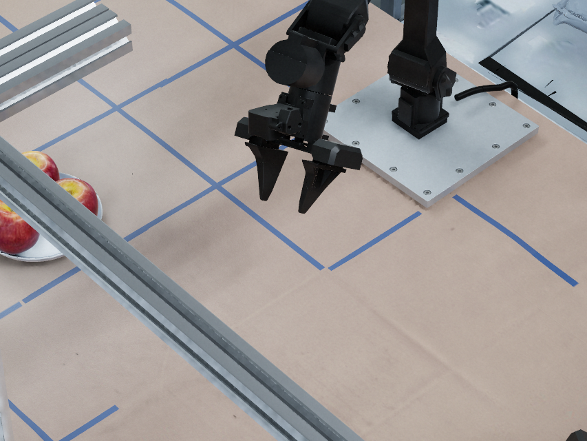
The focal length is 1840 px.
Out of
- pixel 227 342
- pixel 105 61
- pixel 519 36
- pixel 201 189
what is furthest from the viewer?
pixel 519 36

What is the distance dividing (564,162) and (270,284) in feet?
1.686

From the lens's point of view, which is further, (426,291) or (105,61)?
(426,291)

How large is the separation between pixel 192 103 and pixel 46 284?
43.9cm

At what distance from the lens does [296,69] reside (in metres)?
2.292

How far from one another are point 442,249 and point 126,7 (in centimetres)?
75.0

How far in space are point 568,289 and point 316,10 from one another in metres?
0.559

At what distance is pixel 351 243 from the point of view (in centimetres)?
264.8

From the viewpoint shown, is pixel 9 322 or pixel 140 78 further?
pixel 140 78

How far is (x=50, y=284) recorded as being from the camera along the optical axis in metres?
2.584

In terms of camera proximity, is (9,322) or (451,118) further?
(451,118)

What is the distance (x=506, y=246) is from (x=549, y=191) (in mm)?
137

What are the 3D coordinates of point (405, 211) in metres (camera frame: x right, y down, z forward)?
(0.165, -0.013, 2.697)

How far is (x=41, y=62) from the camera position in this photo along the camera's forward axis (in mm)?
1577

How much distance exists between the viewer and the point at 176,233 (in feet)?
8.729

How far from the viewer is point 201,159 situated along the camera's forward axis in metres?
2.777

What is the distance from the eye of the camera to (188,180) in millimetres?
2742

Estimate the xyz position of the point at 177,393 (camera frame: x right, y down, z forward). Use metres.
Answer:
(-0.155, 0.229, 2.441)

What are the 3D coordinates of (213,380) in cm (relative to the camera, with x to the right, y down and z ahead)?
(-5.8, 11.6, 133.7)

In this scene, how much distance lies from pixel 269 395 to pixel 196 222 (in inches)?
54.78

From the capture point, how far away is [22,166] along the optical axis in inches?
57.83

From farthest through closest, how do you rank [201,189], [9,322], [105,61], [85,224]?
[201,189] > [9,322] > [105,61] > [85,224]

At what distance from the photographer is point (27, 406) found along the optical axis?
2421 mm
